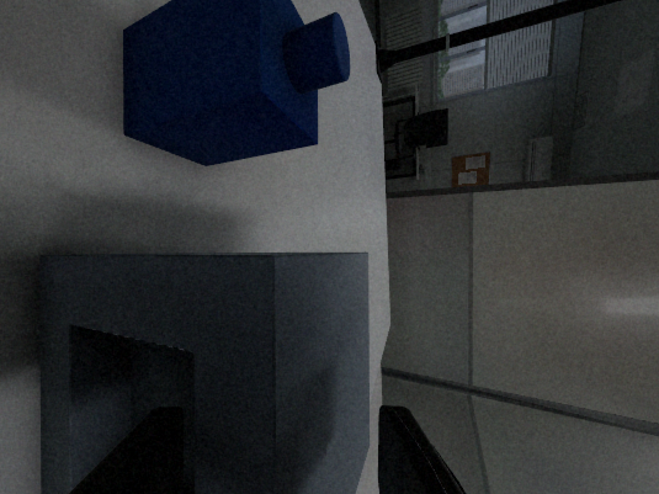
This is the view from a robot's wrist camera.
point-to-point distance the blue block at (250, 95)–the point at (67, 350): 3.7 inches
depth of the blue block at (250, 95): 3.1 inches
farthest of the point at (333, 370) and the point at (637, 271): the point at (637, 271)
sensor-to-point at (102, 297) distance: 2.4 inches
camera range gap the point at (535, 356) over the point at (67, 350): 45.9 inches
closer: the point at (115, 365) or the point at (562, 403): the point at (115, 365)
